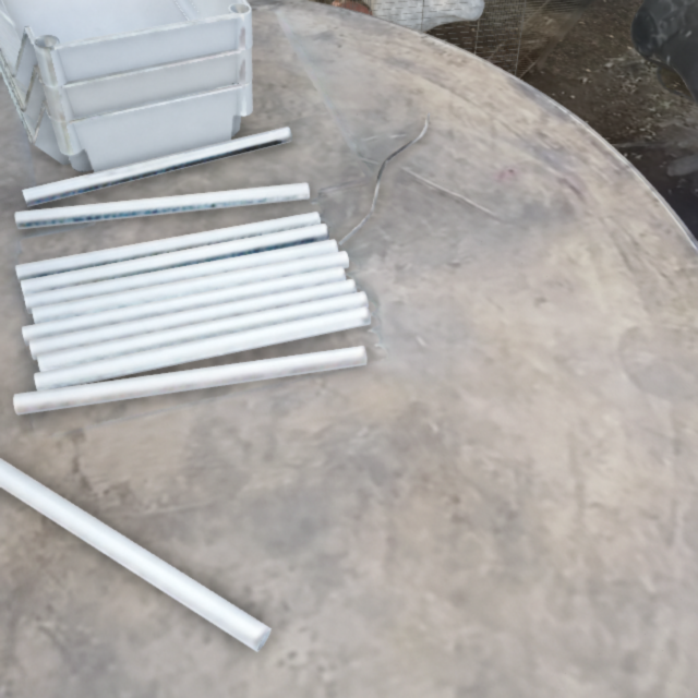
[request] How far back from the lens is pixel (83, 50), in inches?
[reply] 22.2
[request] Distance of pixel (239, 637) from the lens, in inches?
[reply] 16.5
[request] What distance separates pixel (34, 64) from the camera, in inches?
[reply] 23.1
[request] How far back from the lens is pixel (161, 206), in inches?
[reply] 24.7
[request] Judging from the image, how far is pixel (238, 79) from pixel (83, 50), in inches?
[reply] 5.2
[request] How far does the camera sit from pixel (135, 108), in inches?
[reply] 24.2
